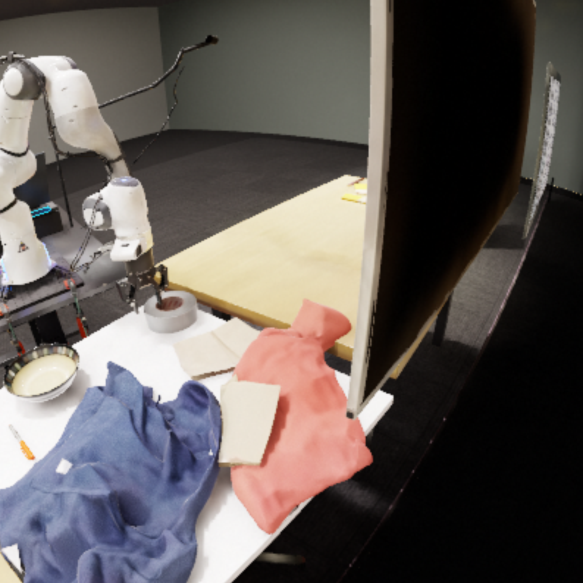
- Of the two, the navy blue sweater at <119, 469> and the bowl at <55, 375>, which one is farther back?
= bowl
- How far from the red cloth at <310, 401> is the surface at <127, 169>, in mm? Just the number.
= 742
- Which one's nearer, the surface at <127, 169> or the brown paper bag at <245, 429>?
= brown paper bag at <245, 429>
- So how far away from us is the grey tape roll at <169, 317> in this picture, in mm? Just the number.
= 1114
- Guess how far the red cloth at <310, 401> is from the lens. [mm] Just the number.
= 838
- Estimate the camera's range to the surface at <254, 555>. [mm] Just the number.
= 610
